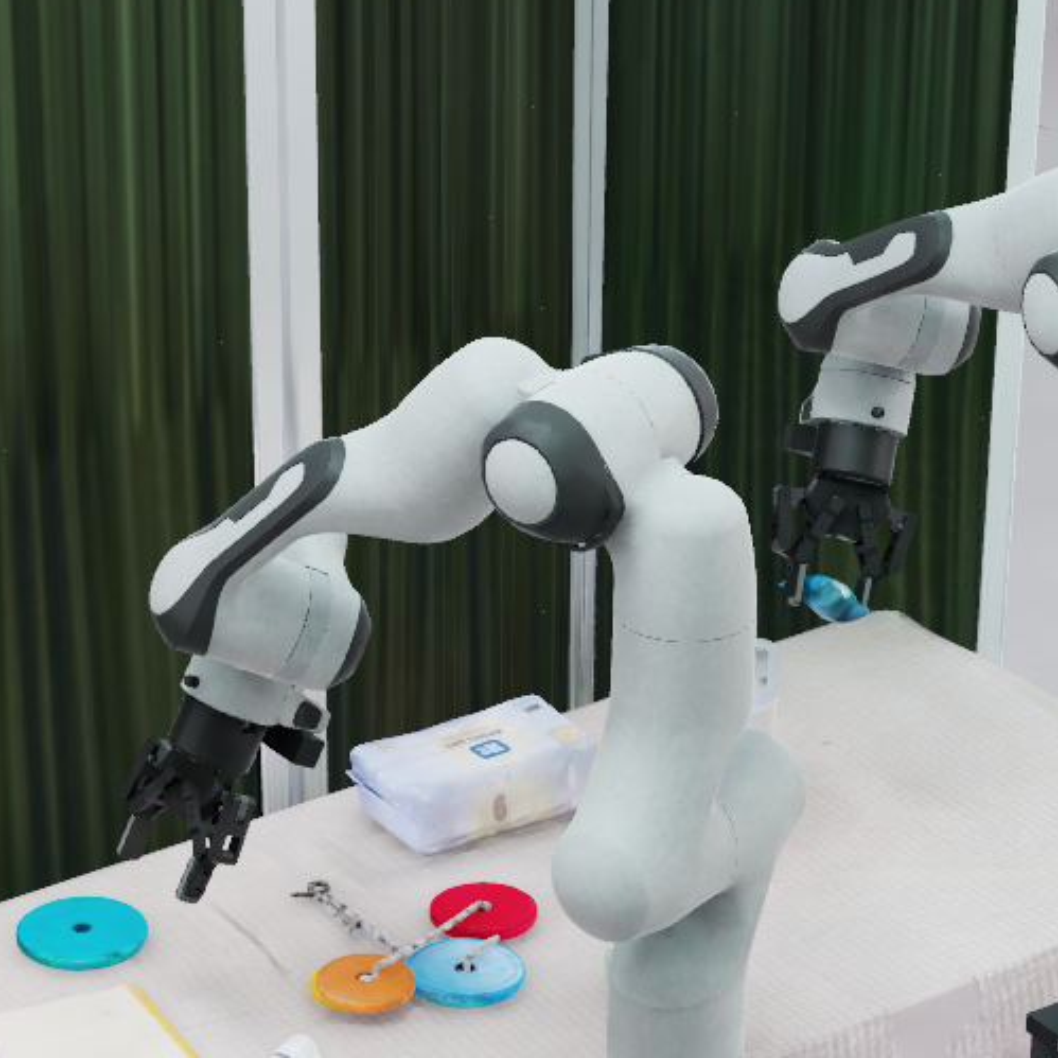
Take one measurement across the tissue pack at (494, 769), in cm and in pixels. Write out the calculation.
Actual size ≈ 22.3 cm
Edge pixels: (364, 809), (591, 741)
Size in pixels = √((591 - 364)² + (809 - 741)²) = 237 px
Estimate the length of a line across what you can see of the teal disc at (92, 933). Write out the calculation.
Actual size ≈ 11.9 cm
Edge pixels: (15, 933), (147, 933)
Size in pixels = 147 - 15 = 132 px
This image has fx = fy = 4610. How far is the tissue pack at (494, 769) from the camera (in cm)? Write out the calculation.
Depth = focal length × actual size / size in pixels = 4610 × 22.3 / 237 = 433.8 cm
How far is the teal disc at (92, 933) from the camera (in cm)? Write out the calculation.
Depth = focal length × actual size / size in pixels = 4610 × 11.9 / 132 = 415.6 cm
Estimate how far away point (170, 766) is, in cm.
391.8
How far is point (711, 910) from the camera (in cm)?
363.7
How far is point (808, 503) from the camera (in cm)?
420.6
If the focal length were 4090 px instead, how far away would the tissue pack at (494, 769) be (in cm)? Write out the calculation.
Depth = focal length × actual size / size in pixels = 4090 × 22.3 / 237 = 384.8 cm
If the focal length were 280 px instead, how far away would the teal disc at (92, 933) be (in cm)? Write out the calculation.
Depth = focal length × actual size / size in pixels = 280 × 11.9 / 132 = 25.2 cm
